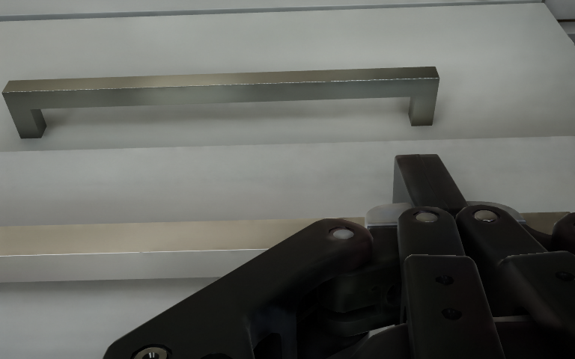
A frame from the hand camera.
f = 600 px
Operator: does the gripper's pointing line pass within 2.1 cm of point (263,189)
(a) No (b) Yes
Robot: (a)
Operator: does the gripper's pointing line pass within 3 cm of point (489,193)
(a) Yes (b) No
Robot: (b)
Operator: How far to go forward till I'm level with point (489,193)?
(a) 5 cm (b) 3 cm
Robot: (a)
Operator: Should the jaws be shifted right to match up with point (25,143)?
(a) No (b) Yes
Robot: (a)
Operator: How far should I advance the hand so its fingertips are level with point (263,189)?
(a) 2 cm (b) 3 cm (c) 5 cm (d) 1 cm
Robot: (c)
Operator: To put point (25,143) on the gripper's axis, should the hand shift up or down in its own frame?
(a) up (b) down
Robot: (b)
